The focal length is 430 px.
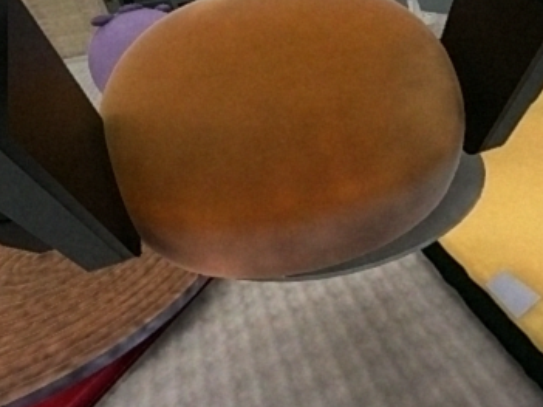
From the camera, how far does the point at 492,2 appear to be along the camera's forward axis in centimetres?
5.9

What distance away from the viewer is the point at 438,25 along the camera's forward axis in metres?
0.58

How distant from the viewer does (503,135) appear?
74 mm

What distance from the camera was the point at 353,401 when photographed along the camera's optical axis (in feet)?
0.43

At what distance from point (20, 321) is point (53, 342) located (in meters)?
0.02

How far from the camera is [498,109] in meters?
0.07

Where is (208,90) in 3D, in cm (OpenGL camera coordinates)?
(-0.8, 1.6, -6.3)

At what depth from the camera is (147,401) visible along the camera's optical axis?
0.16m

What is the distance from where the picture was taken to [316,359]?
0.485 feet

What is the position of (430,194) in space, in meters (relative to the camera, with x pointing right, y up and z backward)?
(0.028, 0.002, -0.070)

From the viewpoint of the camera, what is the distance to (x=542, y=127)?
0.23 metres

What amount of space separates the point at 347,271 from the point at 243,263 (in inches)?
0.63

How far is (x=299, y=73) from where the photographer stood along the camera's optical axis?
0.06 metres

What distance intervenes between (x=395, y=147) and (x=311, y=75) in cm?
1.6

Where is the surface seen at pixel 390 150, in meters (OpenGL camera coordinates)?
(0.019, 0.008, -0.062)
